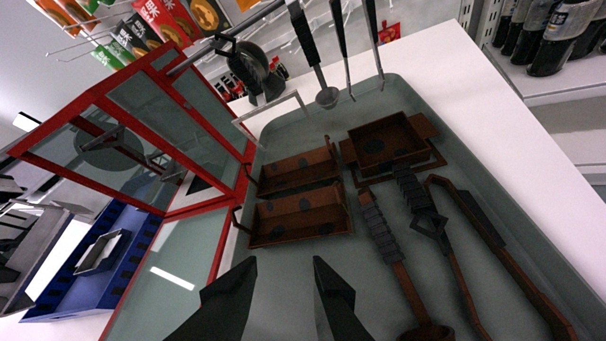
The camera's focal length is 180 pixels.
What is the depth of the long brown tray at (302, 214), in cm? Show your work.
Physical span ~ 11.6 cm
Opposite edges: (245, 232), (350, 205)
Span in pixels = sqrt((350 - 245)**2 + (232 - 205)**2) = 108 px
Depth = focal length * physical span / span in pixels = 180 * 11.6 / 108 = 19.3 cm
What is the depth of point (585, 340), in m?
0.094
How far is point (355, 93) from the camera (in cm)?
31.4
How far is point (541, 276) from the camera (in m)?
0.112
